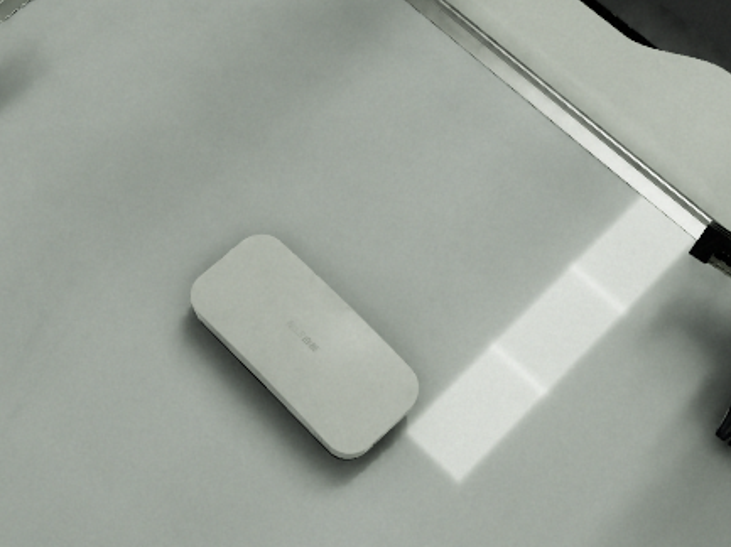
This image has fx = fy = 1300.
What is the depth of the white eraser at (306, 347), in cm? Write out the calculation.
True size ≈ 12.9 cm
Edge pixels: (219, 260), (389, 430)
Size in pixels = √((389 − 219)² + (430 − 260)²) = 240 px
Depth = focal length × true size / size in pixels = 1300 × 12.9 / 240 = 69.9 cm
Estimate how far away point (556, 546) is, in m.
0.668
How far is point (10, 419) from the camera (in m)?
0.681
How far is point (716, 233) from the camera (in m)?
0.668
